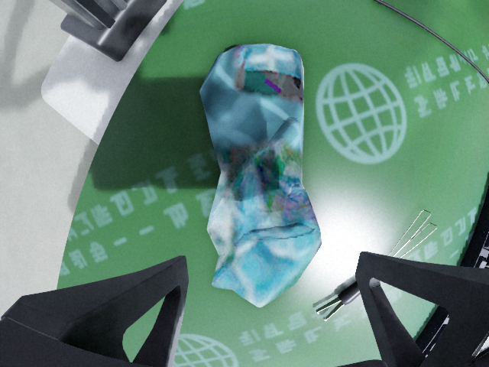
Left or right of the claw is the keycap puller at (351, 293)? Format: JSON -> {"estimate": "right"}
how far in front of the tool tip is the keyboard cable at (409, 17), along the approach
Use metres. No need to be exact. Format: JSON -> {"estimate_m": 0.10}
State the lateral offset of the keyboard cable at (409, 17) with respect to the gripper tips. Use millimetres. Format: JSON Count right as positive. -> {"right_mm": 137}
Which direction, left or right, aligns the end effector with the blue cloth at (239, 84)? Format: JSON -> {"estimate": "left"}
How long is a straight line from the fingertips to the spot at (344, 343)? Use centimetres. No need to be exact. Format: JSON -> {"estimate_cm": 18}
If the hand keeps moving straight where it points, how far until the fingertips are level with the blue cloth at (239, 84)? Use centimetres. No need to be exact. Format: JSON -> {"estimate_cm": 8}
